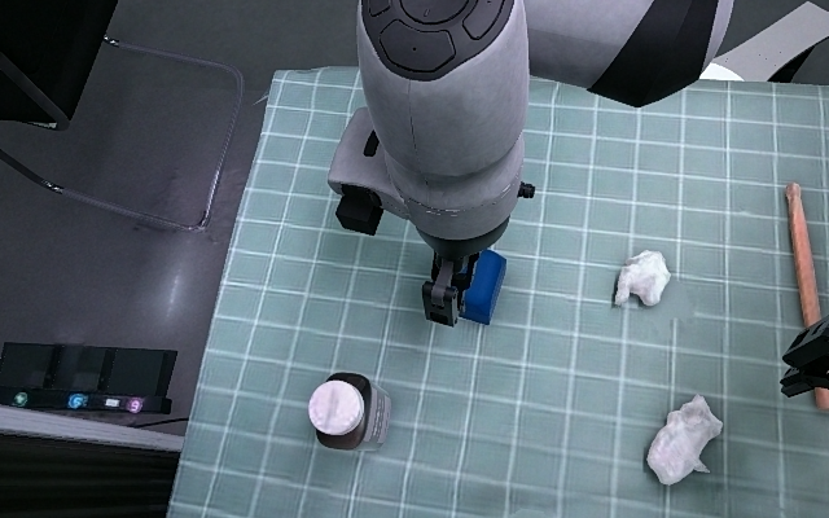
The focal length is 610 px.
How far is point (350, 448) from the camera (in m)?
0.479
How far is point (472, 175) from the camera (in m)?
0.334
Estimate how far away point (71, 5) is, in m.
1.195
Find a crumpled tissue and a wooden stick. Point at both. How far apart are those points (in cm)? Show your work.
Crumpled tissue: at (698, 421), depth ≈ 54.5 cm
Wooden stick: at (795, 214), depth ≈ 62.0 cm
Difference across the image ≈ 23.4 cm
Depth difference = 62.0 - 54.5 = 7.5 cm
Straight-line distance = √(difference across the image² + depth difference²) = √(23.4² + 7.5²) = 24.6 cm
